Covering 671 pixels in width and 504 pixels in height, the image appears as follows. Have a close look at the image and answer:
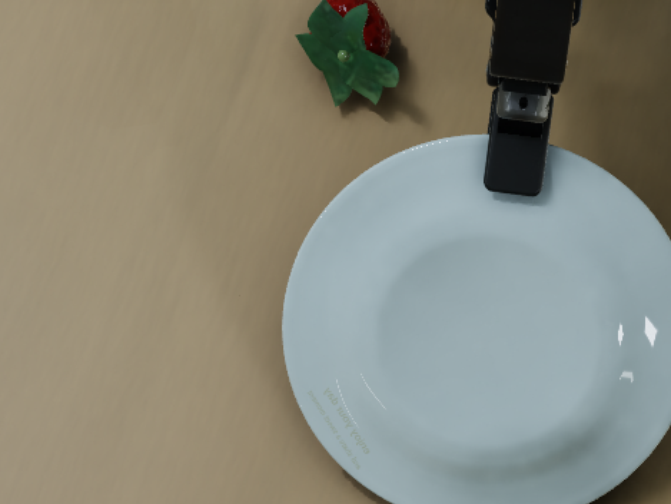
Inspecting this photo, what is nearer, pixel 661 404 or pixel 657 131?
pixel 661 404

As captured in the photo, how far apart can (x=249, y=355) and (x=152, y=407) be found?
0.043m

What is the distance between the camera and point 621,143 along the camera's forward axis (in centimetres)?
110.5

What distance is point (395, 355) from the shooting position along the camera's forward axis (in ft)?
3.378

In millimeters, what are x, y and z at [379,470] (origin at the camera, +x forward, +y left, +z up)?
(1050, -17, -84)

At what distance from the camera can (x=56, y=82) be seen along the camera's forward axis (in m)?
1.119

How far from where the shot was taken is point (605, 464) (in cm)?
104.0

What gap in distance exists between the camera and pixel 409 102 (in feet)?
3.650

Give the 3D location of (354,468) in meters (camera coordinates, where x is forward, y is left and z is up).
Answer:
(1.051, -0.007, -0.084)

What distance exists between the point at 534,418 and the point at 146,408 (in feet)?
0.511

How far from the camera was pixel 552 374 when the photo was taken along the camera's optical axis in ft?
3.363

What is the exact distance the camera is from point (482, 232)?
1011 millimetres

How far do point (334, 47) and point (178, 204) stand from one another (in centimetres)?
8.9

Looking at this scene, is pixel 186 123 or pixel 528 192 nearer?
pixel 528 192

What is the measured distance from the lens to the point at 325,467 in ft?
3.493

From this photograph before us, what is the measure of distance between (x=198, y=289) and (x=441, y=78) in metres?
0.133

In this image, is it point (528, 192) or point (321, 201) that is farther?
point (321, 201)
